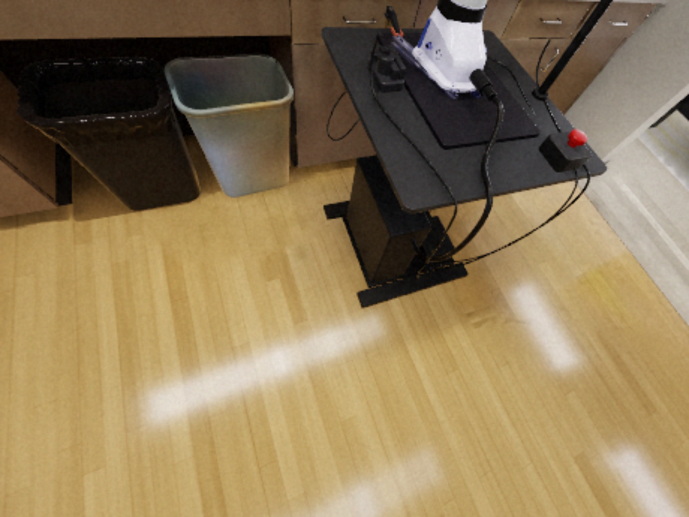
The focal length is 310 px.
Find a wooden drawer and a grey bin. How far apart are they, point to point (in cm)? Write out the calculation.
Wooden drawer: pixel (565, 17), depth: about 133.7 cm
Grey bin: pixel (250, 86), depth: about 125.0 cm
Gap in the image plane: about 136.5 cm
Depth gap = 133.7 - 125.0 = 8.7 cm
Straight-line distance = sqrt(gap in the image plane^2 + depth gap^2) = sqrt(136.5^2 + 8.7^2) = 136.8 cm
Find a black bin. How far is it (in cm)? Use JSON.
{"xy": [140, 161], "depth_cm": 109.7}
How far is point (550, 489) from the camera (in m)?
1.155
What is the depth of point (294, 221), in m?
1.450
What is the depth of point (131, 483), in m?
0.928
